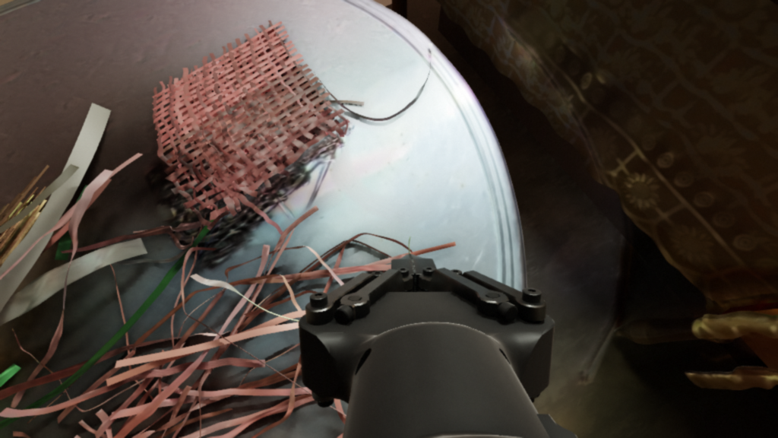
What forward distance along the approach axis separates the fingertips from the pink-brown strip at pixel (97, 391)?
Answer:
36 mm
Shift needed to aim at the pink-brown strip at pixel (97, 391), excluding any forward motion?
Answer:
left 283 mm, down 141 mm
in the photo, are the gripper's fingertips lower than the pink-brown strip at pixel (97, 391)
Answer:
no
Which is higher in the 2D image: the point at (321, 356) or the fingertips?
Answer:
the fingertips
